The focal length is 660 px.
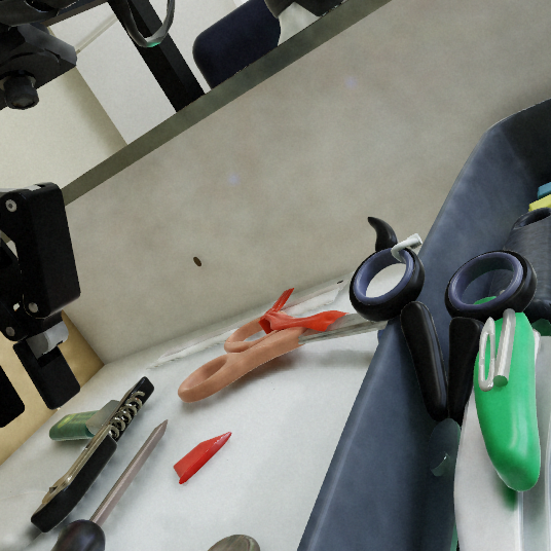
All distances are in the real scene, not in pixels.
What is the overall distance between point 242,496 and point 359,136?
243 mm

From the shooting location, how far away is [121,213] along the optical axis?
54.0 cm

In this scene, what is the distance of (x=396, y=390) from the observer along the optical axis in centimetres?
19.2

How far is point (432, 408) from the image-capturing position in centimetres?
18.2

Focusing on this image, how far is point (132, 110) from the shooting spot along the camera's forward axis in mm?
2166

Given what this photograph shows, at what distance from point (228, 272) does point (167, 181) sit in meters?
0.082

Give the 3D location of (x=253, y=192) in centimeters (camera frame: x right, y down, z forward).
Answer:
(-1.5, -5.8, 47.8)

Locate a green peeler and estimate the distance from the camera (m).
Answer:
[512, 384], 0.153 m

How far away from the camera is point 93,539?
28.6 centimetres

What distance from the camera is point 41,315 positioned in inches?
12.47

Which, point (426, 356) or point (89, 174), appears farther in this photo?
point (89, 174)

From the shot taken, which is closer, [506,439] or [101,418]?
[506,439]

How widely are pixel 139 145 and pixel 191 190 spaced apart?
0.049 meters

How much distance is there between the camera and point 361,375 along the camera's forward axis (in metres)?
0.314

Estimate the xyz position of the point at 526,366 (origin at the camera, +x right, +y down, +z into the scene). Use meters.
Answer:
(0.063, 0.023, 0.162)

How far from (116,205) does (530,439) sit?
44.7 centimetres

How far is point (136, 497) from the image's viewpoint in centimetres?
33.4

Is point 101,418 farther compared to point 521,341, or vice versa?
point 101,418

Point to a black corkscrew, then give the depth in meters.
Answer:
(82, 474), 0.363 meters
